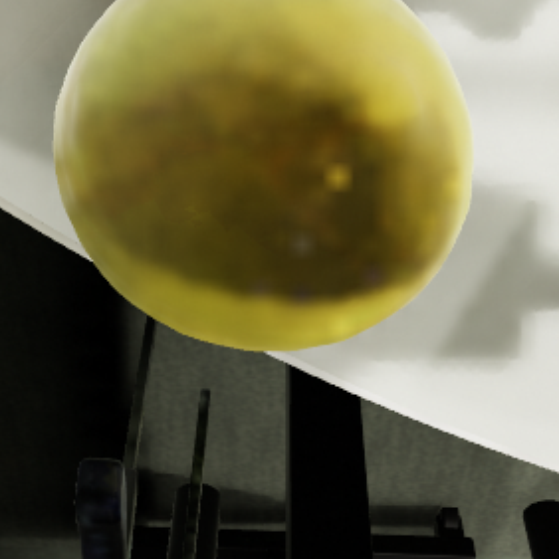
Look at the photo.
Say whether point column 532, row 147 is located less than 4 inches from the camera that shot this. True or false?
False.
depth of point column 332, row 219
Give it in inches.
3.9 inches.
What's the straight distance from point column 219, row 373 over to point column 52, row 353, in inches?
9.0 inches.
